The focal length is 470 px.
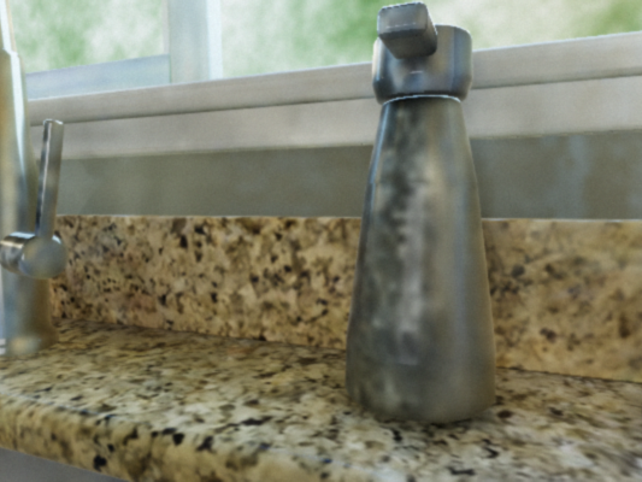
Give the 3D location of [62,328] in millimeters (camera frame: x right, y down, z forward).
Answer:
(-227, 77, 410)

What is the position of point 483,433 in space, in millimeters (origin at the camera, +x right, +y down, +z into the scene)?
(78, 93, 228)

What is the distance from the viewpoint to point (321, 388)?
0.919 feet

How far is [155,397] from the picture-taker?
27.0 centimetres

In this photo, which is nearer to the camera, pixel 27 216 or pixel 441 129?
pixel 441 129

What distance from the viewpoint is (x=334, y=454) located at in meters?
0.210

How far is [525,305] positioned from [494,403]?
0.234ft

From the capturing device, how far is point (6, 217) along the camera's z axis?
0.331m

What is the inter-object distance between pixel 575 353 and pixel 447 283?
0.397 feet

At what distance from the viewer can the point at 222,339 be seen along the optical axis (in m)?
0.376

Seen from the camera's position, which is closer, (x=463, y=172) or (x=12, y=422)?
(x=463, y=172)

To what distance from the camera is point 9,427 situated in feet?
0.859

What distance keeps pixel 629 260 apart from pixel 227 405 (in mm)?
246

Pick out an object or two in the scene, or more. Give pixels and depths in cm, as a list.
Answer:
- metal soap dispenser [435,292]: 23.3 cm

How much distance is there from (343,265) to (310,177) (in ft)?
0.247

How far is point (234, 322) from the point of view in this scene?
0.376m

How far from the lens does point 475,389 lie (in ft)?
0.786

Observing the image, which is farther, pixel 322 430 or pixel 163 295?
pixel 163 295
